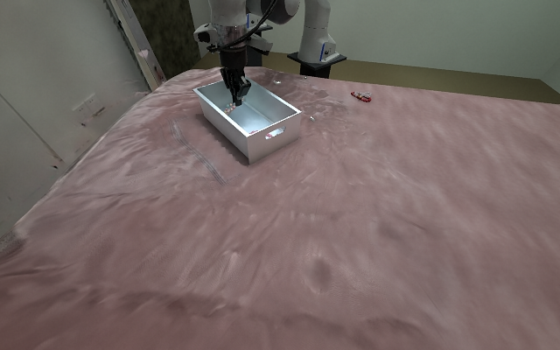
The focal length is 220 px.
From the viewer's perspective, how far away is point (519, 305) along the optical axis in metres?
0.381

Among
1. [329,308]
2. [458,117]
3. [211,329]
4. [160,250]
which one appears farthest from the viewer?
[458,117]

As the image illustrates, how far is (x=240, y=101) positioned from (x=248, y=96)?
8.0cm

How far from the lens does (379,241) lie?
45.6 centimetres

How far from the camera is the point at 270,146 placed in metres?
0.617

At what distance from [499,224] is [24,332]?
854mm

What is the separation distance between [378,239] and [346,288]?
0.430 feet

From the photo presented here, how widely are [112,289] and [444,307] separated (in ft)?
1.822

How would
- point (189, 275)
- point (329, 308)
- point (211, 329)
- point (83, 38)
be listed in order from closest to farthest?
point (211, 329)
point (329, 308)
point (189, 275)
point (83, 38)

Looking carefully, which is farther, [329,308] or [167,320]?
[329,308]

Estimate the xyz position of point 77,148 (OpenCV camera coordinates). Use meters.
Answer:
(-1.110, -0.146, 1.216)

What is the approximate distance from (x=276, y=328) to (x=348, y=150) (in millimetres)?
481

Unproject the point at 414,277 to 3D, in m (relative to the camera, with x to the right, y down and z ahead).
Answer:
(0.249, 0.191, 0.412)

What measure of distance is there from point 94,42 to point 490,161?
1.861 meters

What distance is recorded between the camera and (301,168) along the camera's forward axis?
1.948 ft

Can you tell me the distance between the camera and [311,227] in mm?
468

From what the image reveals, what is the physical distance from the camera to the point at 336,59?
112.0 cm

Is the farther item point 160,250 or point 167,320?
point 160,250

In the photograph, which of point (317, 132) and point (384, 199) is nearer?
point (384, 199)

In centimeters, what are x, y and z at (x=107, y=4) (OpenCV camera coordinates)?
(-98.3, -96.8, 126.3)

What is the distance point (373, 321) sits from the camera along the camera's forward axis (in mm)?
342

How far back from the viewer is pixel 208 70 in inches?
38.11

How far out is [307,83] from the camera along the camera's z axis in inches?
36.06
